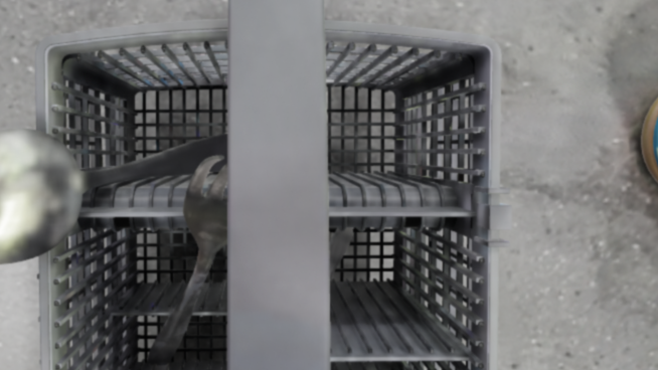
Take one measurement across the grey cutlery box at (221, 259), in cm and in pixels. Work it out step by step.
Actual size ≈ 15.1 cm
Edges: (38, 259), (498, 261)
Apparent size = √((498 - 38)² + (261 - 259)²) = 460 px
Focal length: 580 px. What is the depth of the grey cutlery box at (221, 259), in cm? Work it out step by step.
Depth = focal length · actual size / apparent size = 580 · 15.1 / 460 = 19.0 cm
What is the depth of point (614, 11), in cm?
33.8
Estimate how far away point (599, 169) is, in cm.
34.4
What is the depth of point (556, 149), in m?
0.342
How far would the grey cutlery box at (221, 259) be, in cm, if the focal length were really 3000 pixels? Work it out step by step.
Depth = focal length · actual size / apparent size = 3000 · 15.1 / 460 = 98.5 cm
